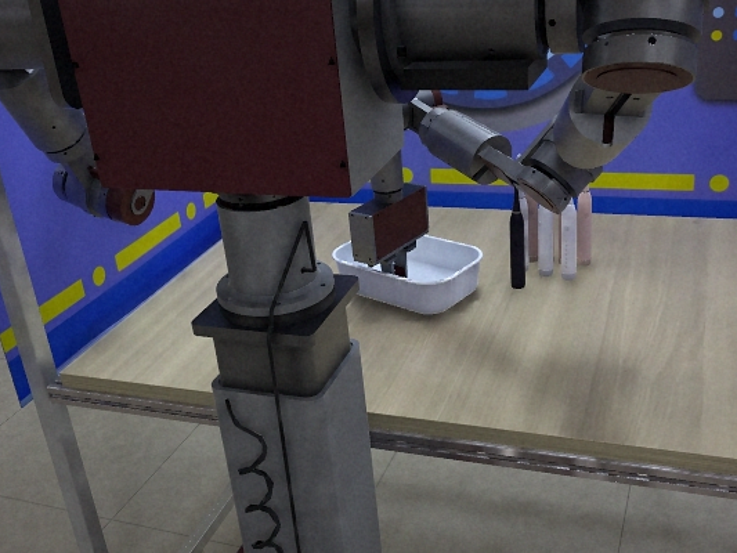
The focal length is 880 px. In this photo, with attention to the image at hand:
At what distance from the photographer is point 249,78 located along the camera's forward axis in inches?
31.79

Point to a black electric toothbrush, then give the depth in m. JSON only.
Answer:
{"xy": [516, 219], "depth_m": 1.408}

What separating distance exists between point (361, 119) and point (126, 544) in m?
1.593

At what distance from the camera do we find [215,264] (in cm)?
167.3

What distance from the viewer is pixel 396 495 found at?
2164mm

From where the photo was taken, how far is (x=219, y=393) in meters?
1.013

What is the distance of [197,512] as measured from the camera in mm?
2179

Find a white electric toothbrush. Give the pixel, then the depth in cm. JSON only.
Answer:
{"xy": [570, 216], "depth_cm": 142.3}

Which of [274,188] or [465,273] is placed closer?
[274,188]

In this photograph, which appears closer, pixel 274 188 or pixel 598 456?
pixel 274 188

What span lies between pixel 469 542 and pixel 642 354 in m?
0.914

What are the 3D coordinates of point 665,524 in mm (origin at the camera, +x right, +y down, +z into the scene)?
(676, 564, 1985)

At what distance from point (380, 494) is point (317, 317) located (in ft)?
4.298

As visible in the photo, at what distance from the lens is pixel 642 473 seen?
1060 millimetres

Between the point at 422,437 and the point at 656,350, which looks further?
the point at 656,350

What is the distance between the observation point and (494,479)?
218.6 centimetres

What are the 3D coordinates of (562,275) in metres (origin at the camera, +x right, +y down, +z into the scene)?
(0.327, -0.001, 1.478)

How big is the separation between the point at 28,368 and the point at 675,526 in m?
1.434

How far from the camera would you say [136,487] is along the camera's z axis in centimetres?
229.2
